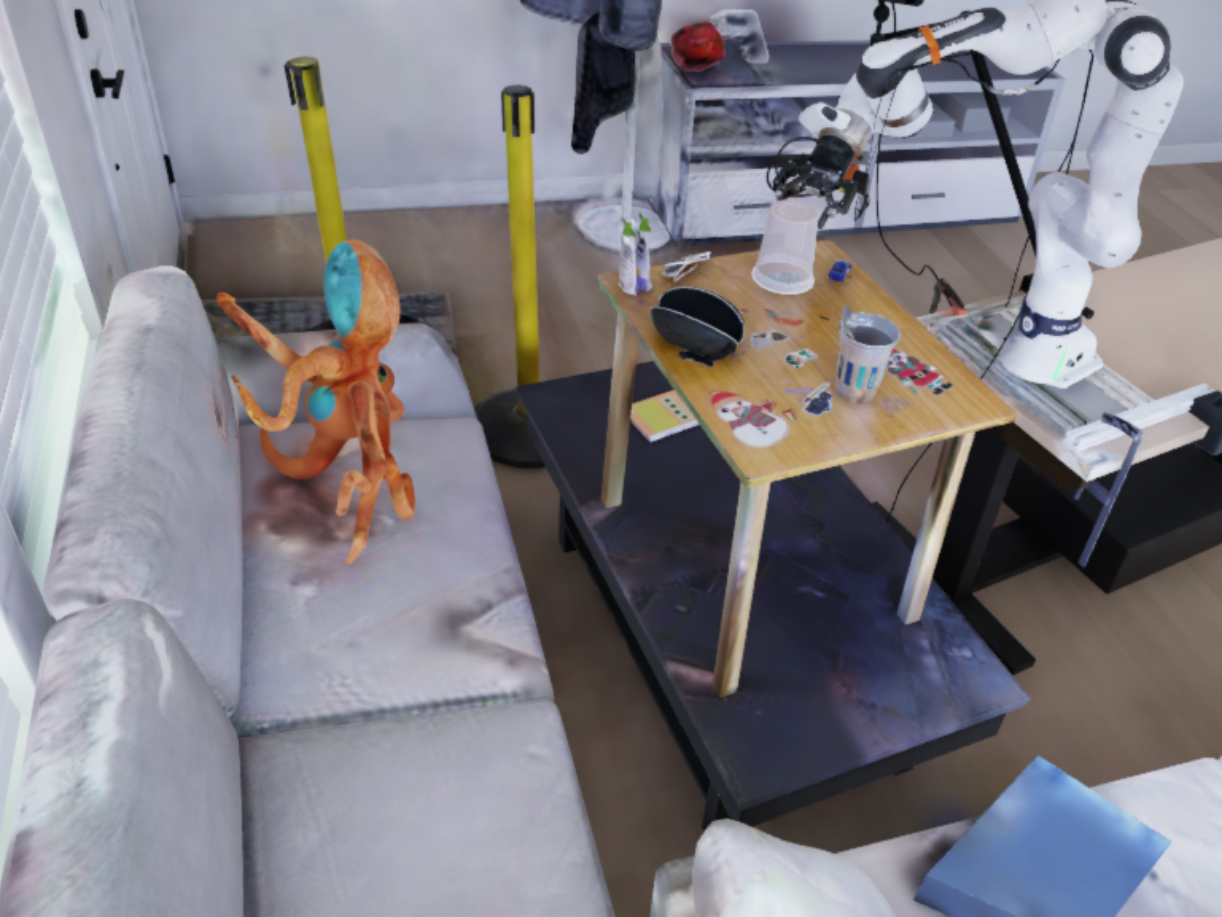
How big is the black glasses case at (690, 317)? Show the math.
Physical size ~ 16.5 cm
Opposite edges: (658, 303), (742, 340)
Size in pixels = sqrt((742 - 658)**2 + (340 - 303)**2) = 92 px
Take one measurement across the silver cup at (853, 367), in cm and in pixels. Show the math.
Physical size ~ 14.4 cm
Opposite edges: (841, 398), (875, 315)
Size in pixels = sqrt((875 - 841)**2 + (398 - 315)**2) = 90 px
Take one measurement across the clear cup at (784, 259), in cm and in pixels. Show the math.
Physical size ~ 16.9 cm
Opposite edges: (782, 294), (789, 199)
Size in pixels = sqrt((789 - 782)**2 + (294 - 199)**2) = 95 px
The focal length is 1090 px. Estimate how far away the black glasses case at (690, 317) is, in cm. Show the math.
Distance from the camera = focal length * physical size / size in pixels = 1090 * 16.5 / 92 = 195.5 cm
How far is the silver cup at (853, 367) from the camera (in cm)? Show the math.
Distance from the camera = focal length * physical size / size in pixels = 1090 * 14.4 / 90 = 174.4 cm
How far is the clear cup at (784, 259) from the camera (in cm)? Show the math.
Distance from the camera = focal length * physical size / size in pixels = 1090 * 16.9 / 95 = 193.9 cm
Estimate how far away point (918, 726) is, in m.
1.936
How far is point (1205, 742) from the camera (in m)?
2.473
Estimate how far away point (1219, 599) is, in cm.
284.3
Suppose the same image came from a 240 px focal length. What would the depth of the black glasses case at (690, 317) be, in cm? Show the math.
Distance from the camera = focal length * physical size / size in pixels = 240 * 16.5 / 92 = 43.0 cm
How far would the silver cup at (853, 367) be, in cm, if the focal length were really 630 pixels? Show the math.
Distance from the camera = focal length * physical size / size in pixels = 630 * 14.4 / 90 = 100.8 cm
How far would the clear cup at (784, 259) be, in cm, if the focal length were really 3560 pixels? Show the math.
Distance from the camera = focal length * physical size / size in pixels = 3560 * 16.9 / 95 = 633.3 cm
